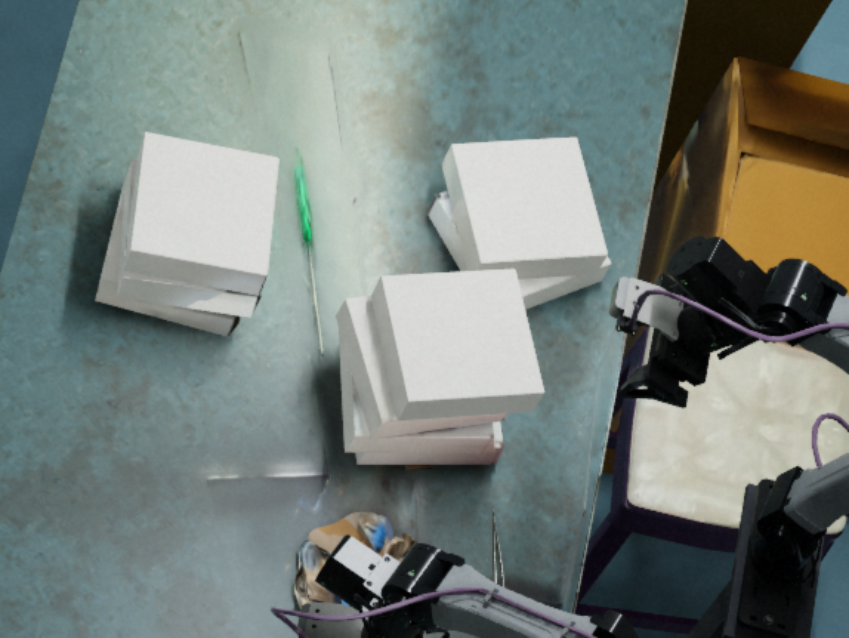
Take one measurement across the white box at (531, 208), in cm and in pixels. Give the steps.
Real size ≈ 17.3 cm
Edges: (454, 214), (594, 204)
Apparent size = √((594 - 454)² + (214 - 204)²) = 140 px
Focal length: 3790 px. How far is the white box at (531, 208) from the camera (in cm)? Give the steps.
Distance from the camera = focal length × real size / apparent size = 3790 × 17.3 / 140 = 468.3 cm
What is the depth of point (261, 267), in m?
4.433
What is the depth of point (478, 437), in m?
4.446
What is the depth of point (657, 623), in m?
5.135
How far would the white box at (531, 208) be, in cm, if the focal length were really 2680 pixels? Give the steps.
Distance from the camera = focal length × real size / apparent size = 2680 × 17.3 / 140 = 331.2 cm
